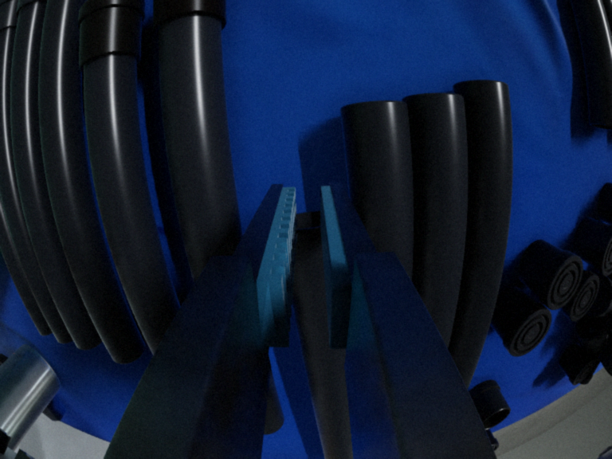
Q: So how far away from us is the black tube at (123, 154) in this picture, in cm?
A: 9
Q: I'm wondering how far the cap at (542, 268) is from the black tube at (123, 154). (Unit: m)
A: 0.20
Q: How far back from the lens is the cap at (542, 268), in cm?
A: 10
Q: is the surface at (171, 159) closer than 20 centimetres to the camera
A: yes
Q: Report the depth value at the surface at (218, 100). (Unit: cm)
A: 8
